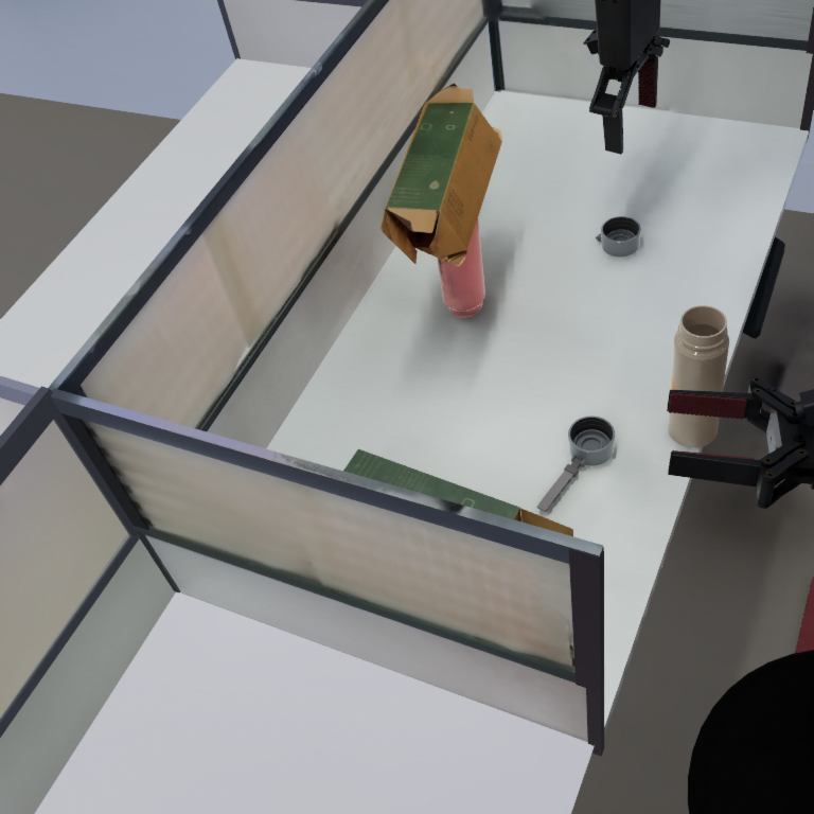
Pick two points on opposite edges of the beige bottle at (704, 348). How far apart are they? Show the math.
Real span: about 5.5 cm
Endpoints: (674, 346), (728, 350)
Apparent span = sqrt((728 - 674)^2 + (350 - 346)^2) = 54 px
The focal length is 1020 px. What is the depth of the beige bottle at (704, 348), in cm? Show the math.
Depth = focal length * real span / apparent span = 1020 * 5.5 / 54 = 103.9 cm
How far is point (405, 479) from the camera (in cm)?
114.0
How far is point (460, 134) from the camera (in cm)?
122.9
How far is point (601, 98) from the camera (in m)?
1.23
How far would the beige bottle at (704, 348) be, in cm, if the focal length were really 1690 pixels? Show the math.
Depth = focal length * real span / apparent span = 1690 * 5.5 / 54 = 172.1 cm
